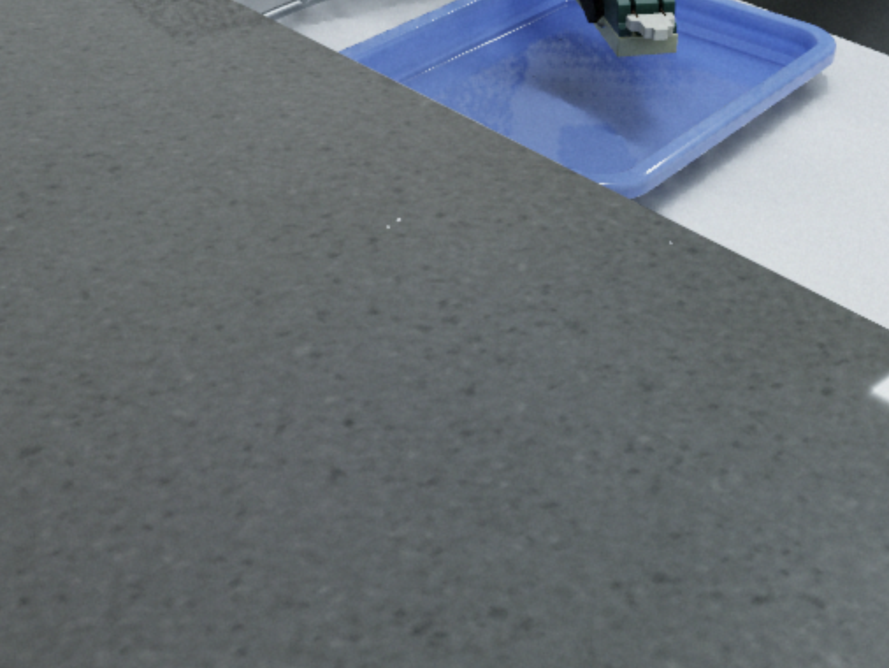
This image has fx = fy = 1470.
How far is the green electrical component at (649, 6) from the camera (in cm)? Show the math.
Actual size ≈ 4.8 cm
Endpoints: (604, 6), (675, 6)
Apparent size = 675 - 604 = 71 px
Distance = focal length × actual size / apparent size = 1470 × 4.8 / 71 = 99.4 cm
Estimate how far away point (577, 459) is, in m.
0.563
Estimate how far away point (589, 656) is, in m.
0.478
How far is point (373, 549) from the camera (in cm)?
51.3
